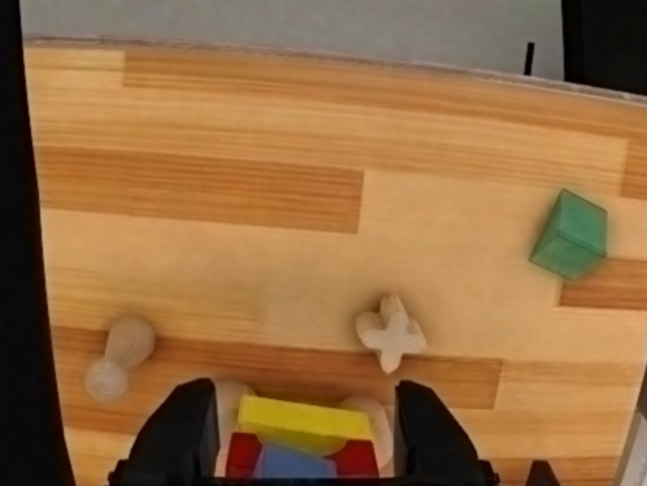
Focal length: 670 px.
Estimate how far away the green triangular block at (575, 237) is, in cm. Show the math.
Real span: about 4.0 cm
Edges: (558, 275), (592, 204)
Apparent span = sqrt((592 - 558)^2 + (275 - 204)^2) = 79 px
Depth = focal length * real span / apparent span = 670 * 4.0 / 79 = 33.9 cm
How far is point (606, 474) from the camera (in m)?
0.360
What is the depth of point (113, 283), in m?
0.323
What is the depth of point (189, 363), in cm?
33.3
